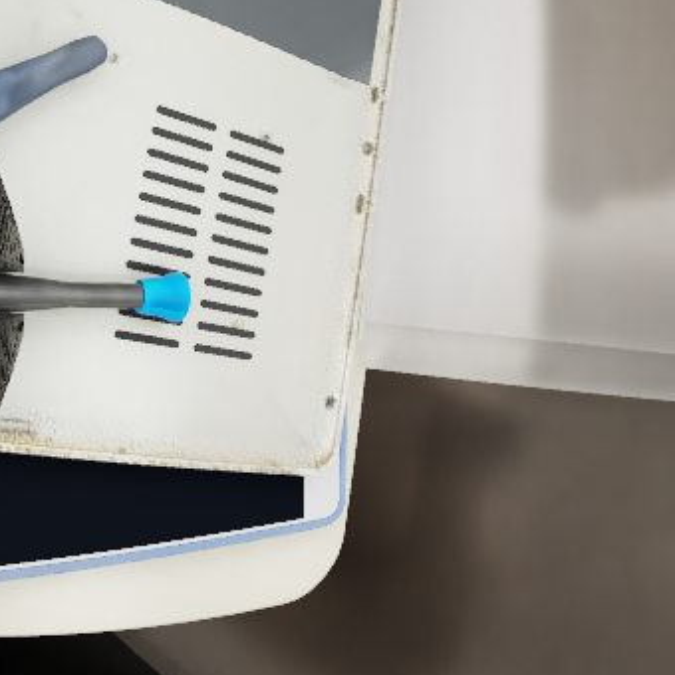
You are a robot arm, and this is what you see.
- The printer paper seen at (x=616, y=151) is further than the blue capped black screwdriver seen at (x=161, y=290) by how much?
- ~0.038 m
- Estimate how far from the lens pixel (x=263, y=570) is.
- ~0.264 m
- Give the depth of pixel (x=128, y=423) relative to the camera.
- ~0.218 m
- Find the distance between pixel (x=471, y=322) and the camera.
- ~0.265 m
